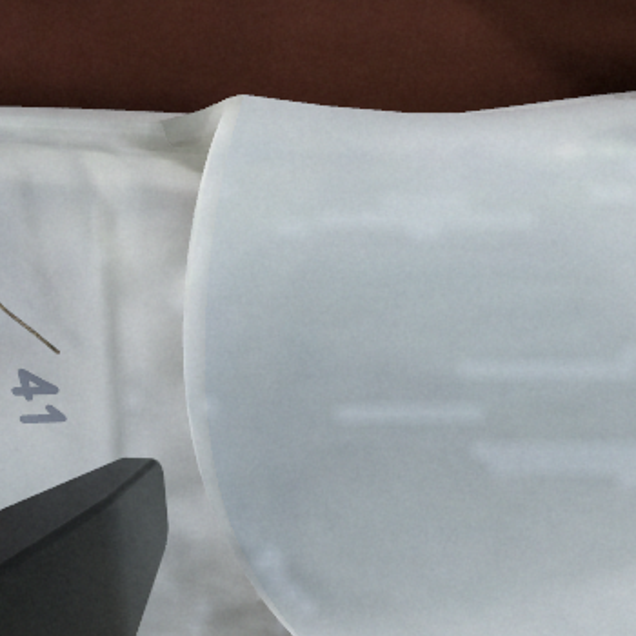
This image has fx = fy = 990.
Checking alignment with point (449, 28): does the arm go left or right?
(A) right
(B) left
B
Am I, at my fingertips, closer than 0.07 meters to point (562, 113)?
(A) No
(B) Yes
B
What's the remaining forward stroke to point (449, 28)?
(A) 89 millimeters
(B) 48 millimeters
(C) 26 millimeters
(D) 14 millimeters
B
